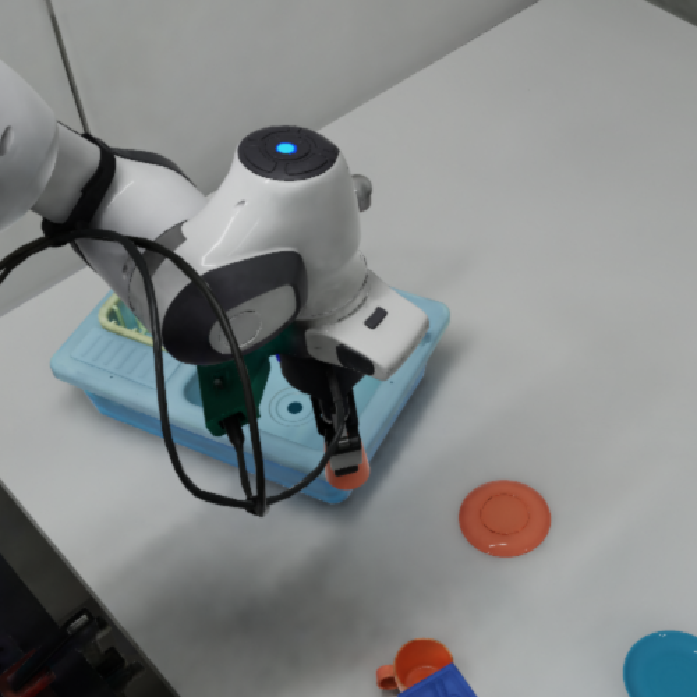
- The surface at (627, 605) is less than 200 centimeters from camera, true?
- yes
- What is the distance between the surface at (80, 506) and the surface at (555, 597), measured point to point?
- 53 centimeters
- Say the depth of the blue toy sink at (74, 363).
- 144 centimeters
